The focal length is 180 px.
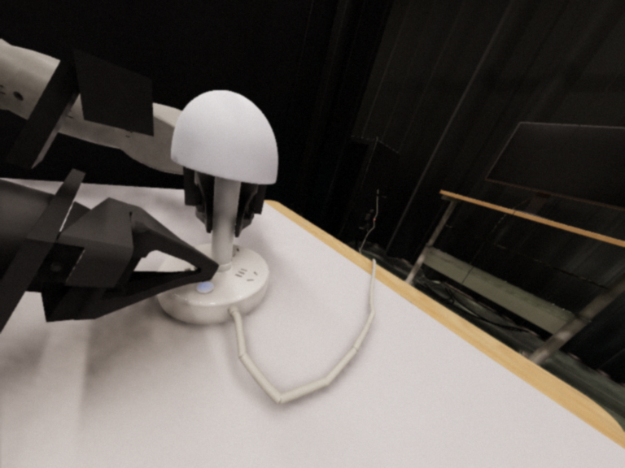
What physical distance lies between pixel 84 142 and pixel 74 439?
4.105 ft

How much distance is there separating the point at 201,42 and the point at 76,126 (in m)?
0.980

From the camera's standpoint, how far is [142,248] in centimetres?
10.9

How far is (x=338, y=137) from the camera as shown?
1339 millimetres

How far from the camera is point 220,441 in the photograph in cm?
11.3

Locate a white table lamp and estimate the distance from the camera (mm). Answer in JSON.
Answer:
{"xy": [237, 129], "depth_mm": 130}

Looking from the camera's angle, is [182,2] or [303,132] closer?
[182,2]

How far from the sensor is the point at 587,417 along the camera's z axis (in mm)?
218

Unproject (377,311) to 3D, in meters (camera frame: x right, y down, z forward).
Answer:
(0.092, 0.111, 0.258)

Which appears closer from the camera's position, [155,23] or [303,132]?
[155,23]

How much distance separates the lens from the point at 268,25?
3.238ft

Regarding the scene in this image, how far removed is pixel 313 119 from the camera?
131.9 cm

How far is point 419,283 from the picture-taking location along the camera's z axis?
63.39 inches

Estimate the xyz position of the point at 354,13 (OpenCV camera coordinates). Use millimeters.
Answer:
(257, -1356, 1113)

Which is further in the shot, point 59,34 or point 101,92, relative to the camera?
point 59,34

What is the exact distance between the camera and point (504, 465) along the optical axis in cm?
13.9

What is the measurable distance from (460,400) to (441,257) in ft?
4.645

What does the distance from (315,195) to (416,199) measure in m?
0.985
